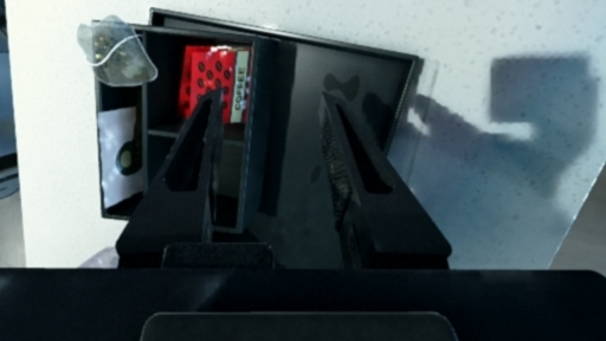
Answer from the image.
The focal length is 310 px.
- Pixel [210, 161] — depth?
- Approximately 8.1 centimeters
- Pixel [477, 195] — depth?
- Approximately 28.7 centimeters
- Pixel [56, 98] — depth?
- Approximately 32.6 centimeters
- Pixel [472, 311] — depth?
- Approximately 5.5 centimeters
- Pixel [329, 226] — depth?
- Approximately 31.5 centimeters
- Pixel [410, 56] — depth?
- Approximately 23.9 centimeters
